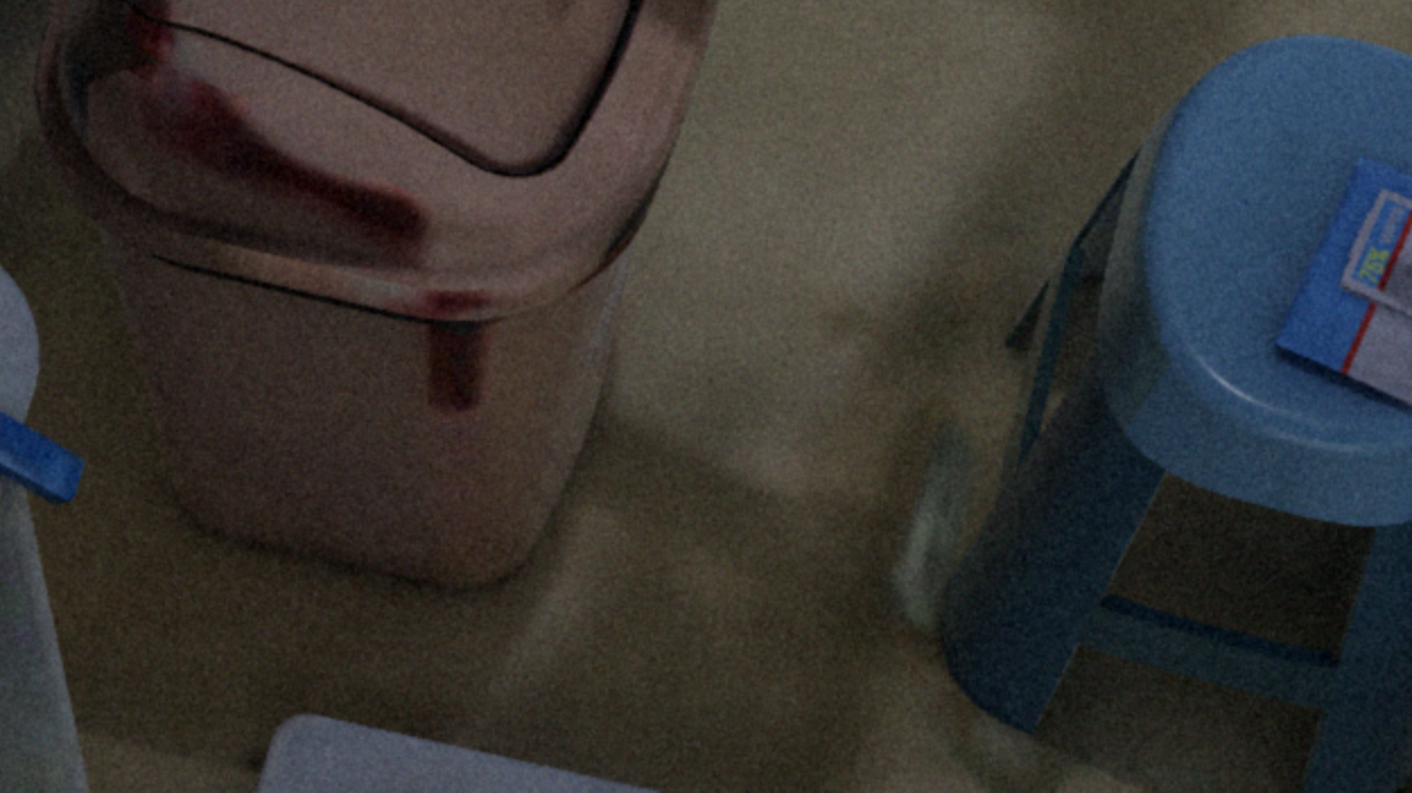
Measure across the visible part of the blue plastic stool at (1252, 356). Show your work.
True size ≈ 46.7 cm
Edges: (1184, 675), (1323, 33)
Size in pixels = √((1323 − 1184)² + (675 − 33)²) = 657 px
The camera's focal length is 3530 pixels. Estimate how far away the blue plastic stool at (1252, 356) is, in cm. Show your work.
Depth = focal length × true size ÷ size in pixels = 3530 × 46.7 ÷ 657 = 250.9 cm
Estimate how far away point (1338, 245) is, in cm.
232.3
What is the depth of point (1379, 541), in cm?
236.8
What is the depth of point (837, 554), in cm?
270.9
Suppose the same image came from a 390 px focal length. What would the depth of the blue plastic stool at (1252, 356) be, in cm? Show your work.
Depth = focal length × true size ÷ size in pixels = 390 × 46.7 ÷ 657 = 27.7 cm
